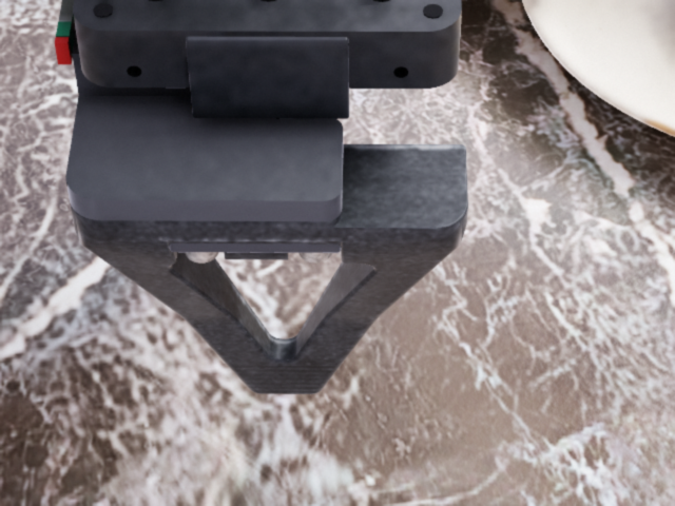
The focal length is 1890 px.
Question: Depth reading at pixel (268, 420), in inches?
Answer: 17.2 inches

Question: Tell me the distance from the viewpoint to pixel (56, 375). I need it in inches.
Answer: 17.6 inches

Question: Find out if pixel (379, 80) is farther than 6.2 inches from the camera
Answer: Yep

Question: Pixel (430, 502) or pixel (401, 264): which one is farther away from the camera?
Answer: Pixel (430, 502)

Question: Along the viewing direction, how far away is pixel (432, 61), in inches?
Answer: 12.4 inches

